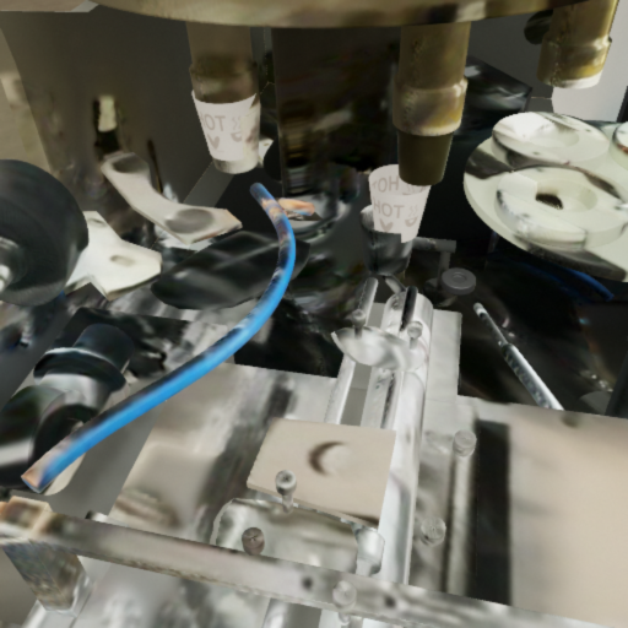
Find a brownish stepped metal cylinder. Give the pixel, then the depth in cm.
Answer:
(425, 106), 38.0 cm

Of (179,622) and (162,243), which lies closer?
(179,622)

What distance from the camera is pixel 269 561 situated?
212 millimetres

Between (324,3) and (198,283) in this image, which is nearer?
(324,3)

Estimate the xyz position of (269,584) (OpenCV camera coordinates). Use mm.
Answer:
(-15, 93, 206)

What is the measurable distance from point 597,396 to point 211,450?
1.354ft

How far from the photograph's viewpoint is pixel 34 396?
1.170 ft

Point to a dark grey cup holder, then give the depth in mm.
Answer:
(382, 258), 480 mm

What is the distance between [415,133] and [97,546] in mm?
306

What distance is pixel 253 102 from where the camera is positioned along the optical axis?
1.393 feet

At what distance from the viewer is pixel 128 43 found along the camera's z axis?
0.684 meters

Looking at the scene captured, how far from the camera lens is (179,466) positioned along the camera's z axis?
33.4cm

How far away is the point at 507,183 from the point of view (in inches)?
17.26

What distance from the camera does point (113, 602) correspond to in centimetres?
27.9

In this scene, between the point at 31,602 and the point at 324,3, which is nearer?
the point at 324,3

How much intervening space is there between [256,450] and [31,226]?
0.196 metres

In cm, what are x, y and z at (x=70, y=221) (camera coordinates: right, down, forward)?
(-16.0, -6.1, 39.3)

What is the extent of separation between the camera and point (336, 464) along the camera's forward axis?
0.861ft

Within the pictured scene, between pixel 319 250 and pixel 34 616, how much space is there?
1.411ft

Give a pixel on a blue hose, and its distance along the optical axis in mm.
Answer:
[259,318], 308 mm
